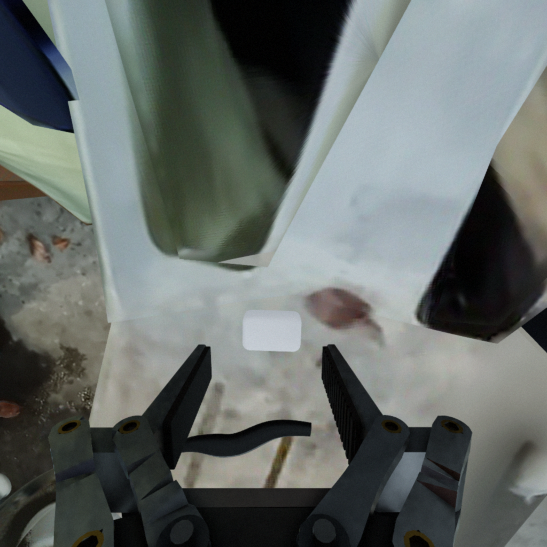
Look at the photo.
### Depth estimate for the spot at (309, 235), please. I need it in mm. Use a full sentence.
The distance between the lens and the spot at (309, 235) is 164 millimetres.

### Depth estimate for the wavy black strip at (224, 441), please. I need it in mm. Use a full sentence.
The distance between the lens and the wavy black strip at (224, 441) is 213 millimetres.

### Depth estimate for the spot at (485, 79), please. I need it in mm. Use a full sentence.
The distance between the lens and the spot at (485, 79) is 106 millimetres.

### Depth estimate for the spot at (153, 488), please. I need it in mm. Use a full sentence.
The distance between the lens and the spot at (153, 488) is 67 millimetres.

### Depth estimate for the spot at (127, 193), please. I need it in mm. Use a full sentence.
The distance between the lens and the spot at (127, 193) is 162 millimetres.

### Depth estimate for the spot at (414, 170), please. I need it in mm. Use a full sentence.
The distance between the lens and the spot at (414, 170) is 133 millimetres.

